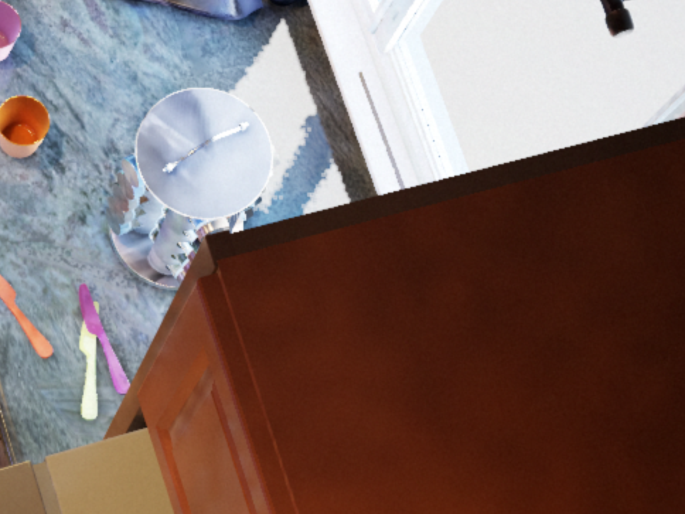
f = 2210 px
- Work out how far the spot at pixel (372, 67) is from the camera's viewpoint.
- approx. 3.29 meters
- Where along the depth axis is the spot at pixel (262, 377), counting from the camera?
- approx. 1.83 meters
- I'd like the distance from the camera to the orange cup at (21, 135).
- approx. 3.22 meters
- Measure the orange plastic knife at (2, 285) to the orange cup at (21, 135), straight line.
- approx. 0.23 meters
